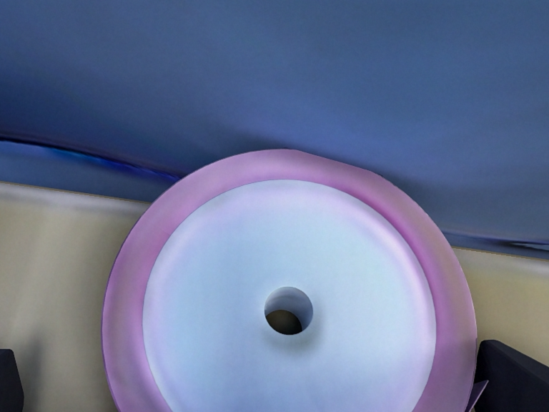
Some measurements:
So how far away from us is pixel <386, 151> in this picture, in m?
0.113 m.

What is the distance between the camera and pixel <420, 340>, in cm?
10.9 cm.

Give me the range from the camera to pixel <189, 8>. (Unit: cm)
9.3 cm.

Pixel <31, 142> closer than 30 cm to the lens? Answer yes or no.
Yes.

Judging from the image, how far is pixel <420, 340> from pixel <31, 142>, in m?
0.137 m.

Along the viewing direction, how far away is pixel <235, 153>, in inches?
5.4 in.

